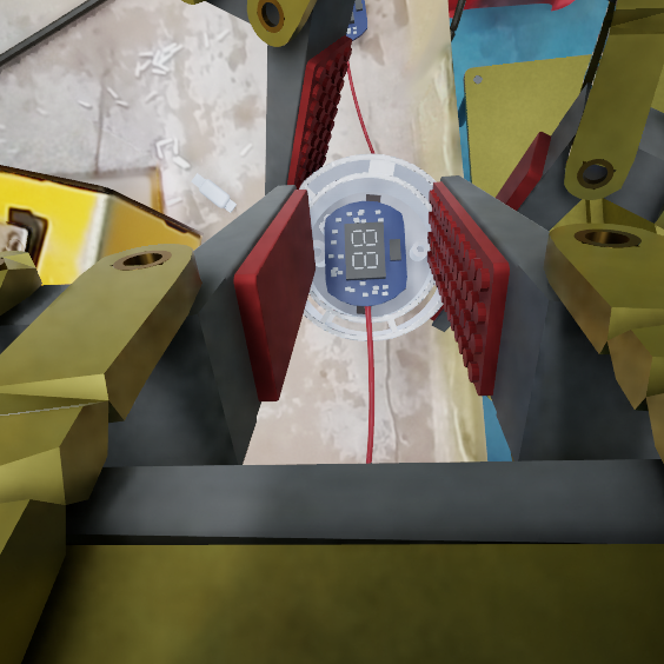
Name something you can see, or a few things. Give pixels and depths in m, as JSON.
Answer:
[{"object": "blue circuit board", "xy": [359, 234], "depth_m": 0.116}, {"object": "red wire", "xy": [369, 351], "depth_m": 0.116}, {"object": "black cable", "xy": [68, 18], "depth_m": 0.199}]

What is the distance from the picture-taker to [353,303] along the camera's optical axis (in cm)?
11.6

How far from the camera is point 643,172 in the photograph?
3.00 inches

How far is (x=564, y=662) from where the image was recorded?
0.016m

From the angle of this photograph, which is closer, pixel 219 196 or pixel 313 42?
pixel 313 42

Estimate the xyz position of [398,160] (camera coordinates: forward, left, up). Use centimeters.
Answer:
(11.5, -1.9, 4.8)

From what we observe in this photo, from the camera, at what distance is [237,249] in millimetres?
62

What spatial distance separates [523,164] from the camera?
0.319ft

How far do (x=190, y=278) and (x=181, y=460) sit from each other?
24 mm

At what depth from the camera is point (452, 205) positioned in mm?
79

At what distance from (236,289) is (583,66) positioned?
0.758 m

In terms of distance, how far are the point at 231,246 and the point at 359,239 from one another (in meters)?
0.059

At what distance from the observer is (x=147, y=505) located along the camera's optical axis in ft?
0.079

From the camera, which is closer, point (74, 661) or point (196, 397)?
point (74, 661)

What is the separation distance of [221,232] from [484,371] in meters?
0.048

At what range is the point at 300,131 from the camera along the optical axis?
0.103 meters

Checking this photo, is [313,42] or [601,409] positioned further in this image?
[313,42]

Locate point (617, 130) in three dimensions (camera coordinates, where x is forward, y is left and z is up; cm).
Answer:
(6.9, -4.9, 3.5)
